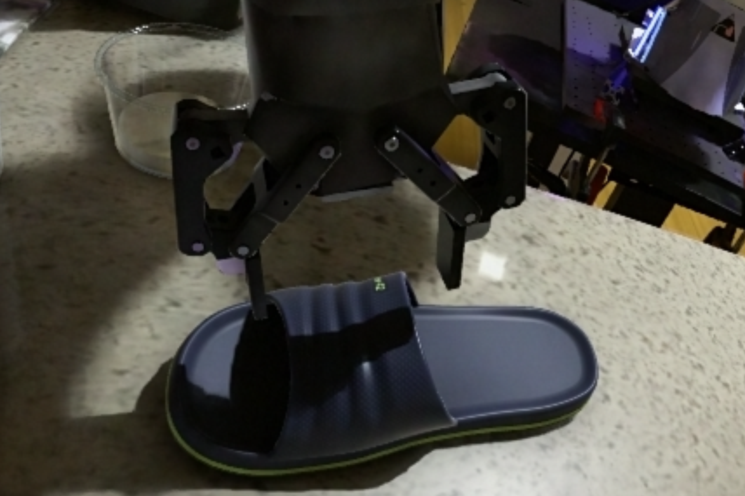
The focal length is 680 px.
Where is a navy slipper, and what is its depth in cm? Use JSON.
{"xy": [350, 355], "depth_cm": 32.8}
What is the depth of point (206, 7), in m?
0.654
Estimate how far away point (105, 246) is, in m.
0.439
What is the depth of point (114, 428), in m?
0.345
